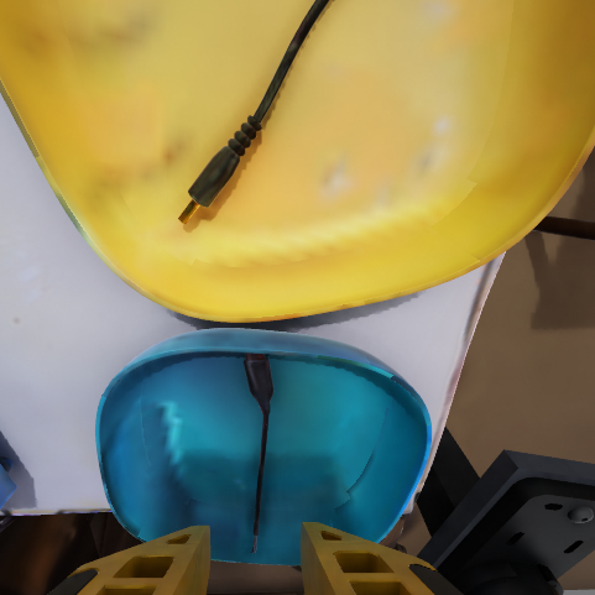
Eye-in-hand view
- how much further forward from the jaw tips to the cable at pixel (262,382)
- 42 millimetres.
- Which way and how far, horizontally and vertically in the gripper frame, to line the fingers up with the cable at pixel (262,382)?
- Right 2 millimetres, up 38 millimetres.
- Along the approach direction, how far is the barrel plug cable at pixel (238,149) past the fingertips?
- 6 millimetres.
